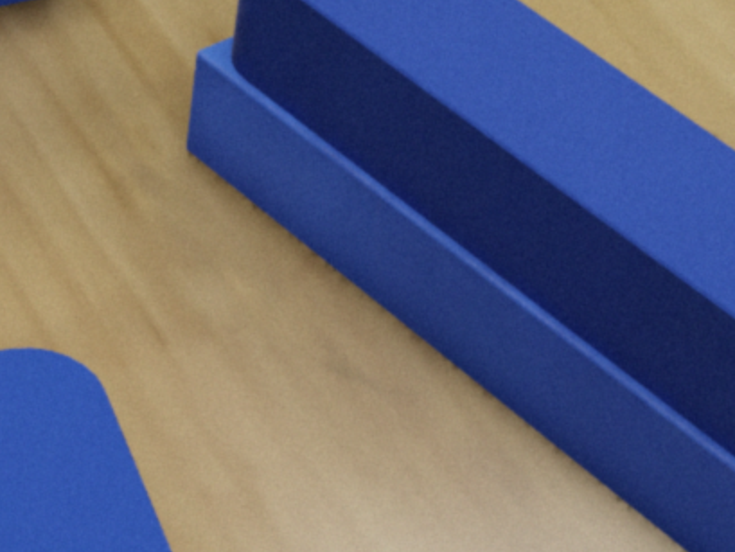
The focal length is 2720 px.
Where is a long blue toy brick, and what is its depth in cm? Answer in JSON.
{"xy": [487, 162], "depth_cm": 38.1}
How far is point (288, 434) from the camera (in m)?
0.39
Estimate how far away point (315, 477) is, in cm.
38.3
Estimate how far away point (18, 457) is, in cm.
29.4
